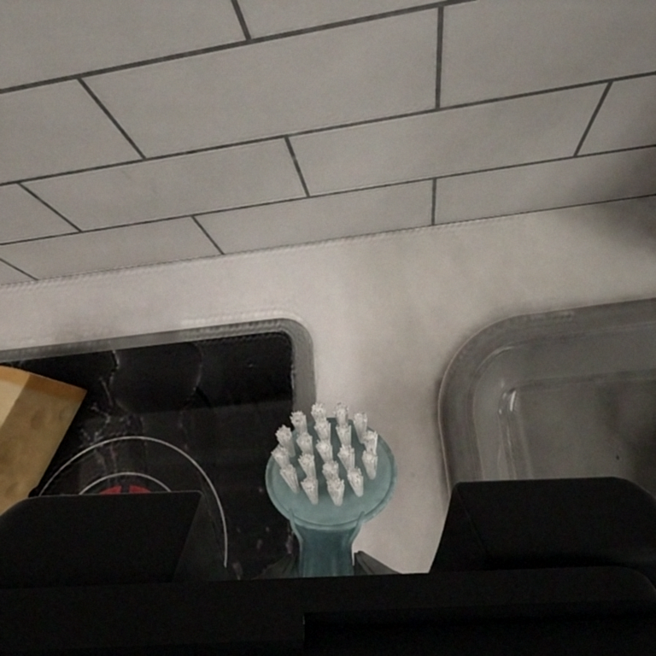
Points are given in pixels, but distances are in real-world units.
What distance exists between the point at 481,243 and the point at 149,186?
0.457 ft

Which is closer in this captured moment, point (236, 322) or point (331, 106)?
point (331, 106)

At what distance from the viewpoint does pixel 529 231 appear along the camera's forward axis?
8.71 inches

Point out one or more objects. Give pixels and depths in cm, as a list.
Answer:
- light blue brush (347, 459): 14.5 cm

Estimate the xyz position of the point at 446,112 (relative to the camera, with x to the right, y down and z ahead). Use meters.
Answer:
(0.038, -0.069, 0.162)

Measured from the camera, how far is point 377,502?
0.149 metres

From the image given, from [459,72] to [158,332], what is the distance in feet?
0.535

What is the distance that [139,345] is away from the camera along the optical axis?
231mm

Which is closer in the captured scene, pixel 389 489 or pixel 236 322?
pixel 389 489

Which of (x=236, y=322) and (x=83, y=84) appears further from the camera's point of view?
(x=236, y=322)

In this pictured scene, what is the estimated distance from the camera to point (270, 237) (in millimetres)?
231

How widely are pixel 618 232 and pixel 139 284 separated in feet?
0.713

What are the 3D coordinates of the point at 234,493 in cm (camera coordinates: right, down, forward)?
(-3.8, 6.6, 20.4)

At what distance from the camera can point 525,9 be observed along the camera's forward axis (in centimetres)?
12.9

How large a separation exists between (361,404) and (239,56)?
0.438 feet

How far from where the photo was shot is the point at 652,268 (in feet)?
0.680

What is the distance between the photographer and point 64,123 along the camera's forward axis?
15.6 cm

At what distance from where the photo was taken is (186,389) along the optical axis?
0.221 meters
